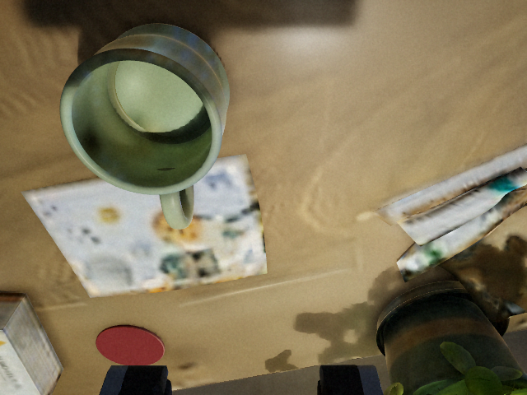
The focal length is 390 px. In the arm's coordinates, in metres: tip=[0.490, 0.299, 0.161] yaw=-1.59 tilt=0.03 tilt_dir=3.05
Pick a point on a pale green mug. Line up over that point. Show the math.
Pale green mug: pixel (110, 113)
Spot straight below the gripper: (257, 78)
Gap right in the image ≈ -0.113 m
Gap up in the image ≈ -0.018 m
Image right, in the arm's axes = (cos(yaw), sin(yaw)) = (cos(-1.59), sin(-1.59)) = (-0.019, -1.000)
Image up, in the arm's axes = (-sin(yaw), cos(yaw)) = (1.000, -0.019)
Move = gap right · image right + gap up · image up = -0.113 · (-0.019, -1.000) + (-0.018) · (1.000, -0.019) = (-0.016, 0.113) m
Goal = tip + move = (0.490, 0.299) + (-0.016, 0.113) = (0.474, 0.412) m
Distance to move = √((-0.016)² + 0.113²) = 0.114 m
Lined up already (within 0.02 m)? 0.114 ≥ 0.02, so no
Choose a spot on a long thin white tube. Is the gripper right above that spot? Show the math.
Long thin white tube: pixel (412, 206)
Spot straight below the gripper: (257, 78)
Gap right in the image ≈ 0.148 m
Gap up in the image ≈ -0.125 m
Image right, in the arm's axes = (cos(yaw), sin(yaw)) = (cos(-1.59), sin(-1.59)) = (-0.019, -1.000)
Image up, in the arm's axes = (-sin(yaw), cos(yaw)) = (1.000, -0.019)
Move = gap right · image right + gap up · image up = 0.148 · (-0.019, -1.000) + (-0.125) · (1.000, -0.019) = (-0.128, -0.146) m
Goal = tip + move = (0.490, 0.299) + (-0.128, -0.146) = (0.362, 0.153) m
Distance to move = √((-0.128)² + (-0.146)²) = 0.194 m
Lined up (within 0.02 m)? 0.194 ≥ 0.02, so no
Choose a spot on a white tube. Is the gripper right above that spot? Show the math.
White tube: pixel (477, 197)
Spot straight below the gripper: (257, 78)
Gap right in the image ≈ 0.204 m
Gap up in the image ≈ -0.110 m
Image right, in the arm's axes = (cos(yaw), sin(yaw)) = (cos(-1.59), sin(-1.59)) = (-0.019, -1.000)
Image up, in the arm's axes = (-sin(yaw), cos(yaw)) = (1.000, -0.019)
Move = gap right · image right + gap up · image up = 0.204 · (-0.019, -1.000) + (-0.110) · (1.000, -0.019) = (-0.114, -0.202) m
Goal = tip + move = (0.490, 0.299) + (-0.114, -0.202) = (0.376, 0.097) m
Distance to move = √((-0.114)² + (-0.202)²) = 0.232 m
Lined up (within 0.02 m)? 0.232 ≥ 0.02, so no
